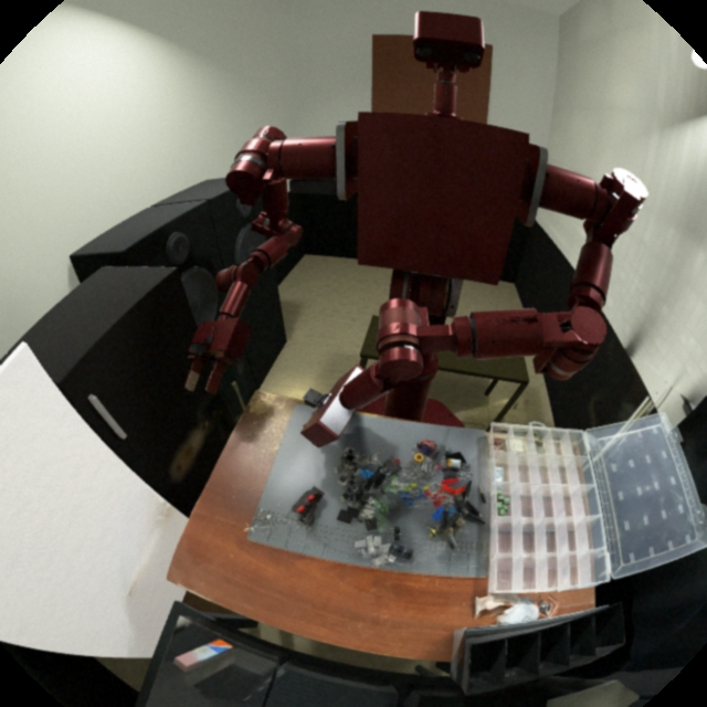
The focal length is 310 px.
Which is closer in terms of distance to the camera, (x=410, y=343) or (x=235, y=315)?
(x=410, y=343)

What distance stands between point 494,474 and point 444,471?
99 millimetres

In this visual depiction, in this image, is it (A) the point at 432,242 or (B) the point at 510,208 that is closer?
(B) the point at 510,208

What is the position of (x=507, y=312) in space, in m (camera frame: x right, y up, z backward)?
(0.204, 0.055, -0.381)

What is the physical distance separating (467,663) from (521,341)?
0.44 metres

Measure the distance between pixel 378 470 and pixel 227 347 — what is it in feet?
1.19

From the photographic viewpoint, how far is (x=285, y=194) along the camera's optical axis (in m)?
0.75

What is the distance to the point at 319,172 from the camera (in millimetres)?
538

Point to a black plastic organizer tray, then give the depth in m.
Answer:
(482, 668), 0.278 m

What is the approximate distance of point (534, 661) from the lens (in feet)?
0.77

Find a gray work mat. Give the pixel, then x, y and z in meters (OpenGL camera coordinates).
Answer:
[291, 471], at (-0.119, -0.225, -0.564)

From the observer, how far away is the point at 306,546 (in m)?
0.46

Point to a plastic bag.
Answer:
[489,604]

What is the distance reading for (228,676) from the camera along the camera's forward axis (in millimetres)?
302

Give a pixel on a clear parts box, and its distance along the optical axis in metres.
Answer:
(552, 492), 0.499 metres

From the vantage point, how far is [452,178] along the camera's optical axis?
45.5 cm

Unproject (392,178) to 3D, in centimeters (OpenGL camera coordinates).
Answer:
(6.8, 30.1, -48.2)

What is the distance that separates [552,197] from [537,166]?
0.08 meters

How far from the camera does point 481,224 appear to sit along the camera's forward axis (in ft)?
1.63

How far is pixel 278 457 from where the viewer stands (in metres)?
0.58

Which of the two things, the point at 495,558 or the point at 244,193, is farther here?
the point at 244,193
